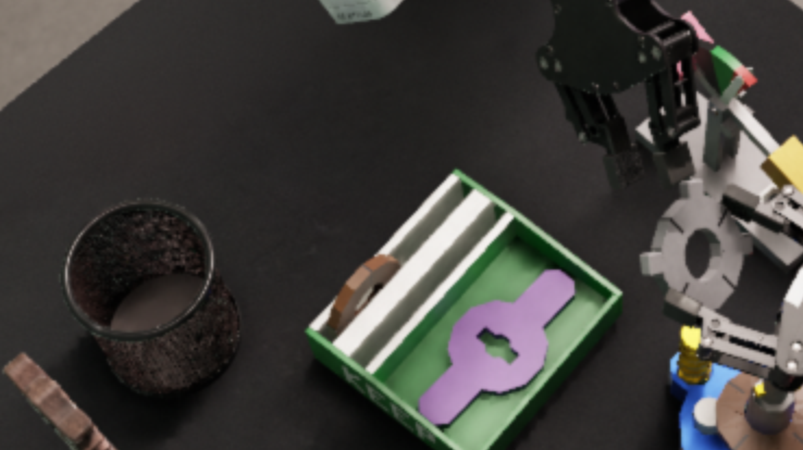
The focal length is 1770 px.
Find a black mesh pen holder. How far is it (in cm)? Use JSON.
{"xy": [175, 322], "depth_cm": 99.5}
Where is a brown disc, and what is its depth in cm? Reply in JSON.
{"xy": [342, 311], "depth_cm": 103.5}
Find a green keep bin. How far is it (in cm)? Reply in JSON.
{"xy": [431, 285], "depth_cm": 107.6}
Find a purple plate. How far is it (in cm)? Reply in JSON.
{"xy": [512, 320], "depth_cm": 106.0}
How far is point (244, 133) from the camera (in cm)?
116.1
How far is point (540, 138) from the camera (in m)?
1.143
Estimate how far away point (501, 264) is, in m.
1.086
